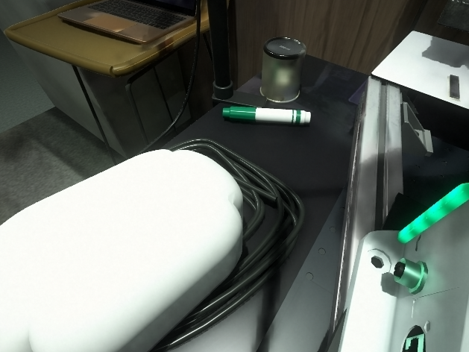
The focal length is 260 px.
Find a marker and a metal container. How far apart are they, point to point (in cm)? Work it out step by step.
Marker: pixel (292, 114), depth ~ 33.6 cm
Metal container: pixel (287, 80), depth ~ 35.3 cm
Difference across the image ~ 5.0 cm
Depth difference = 35.3 - 33.6 = 1.7 cm
Total distance = sqrt(difference across the image**2 + depth difference**2) = sqrt(5.0**2 + 1.7**2) = 5.3 cm
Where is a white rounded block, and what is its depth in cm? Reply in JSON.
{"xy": [51, 283], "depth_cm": 12.2}
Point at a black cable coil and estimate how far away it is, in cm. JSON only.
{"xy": [210, 306], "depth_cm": 19.4}
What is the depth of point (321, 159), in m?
0.31
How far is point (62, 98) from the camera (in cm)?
140.8
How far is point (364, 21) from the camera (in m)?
0.72
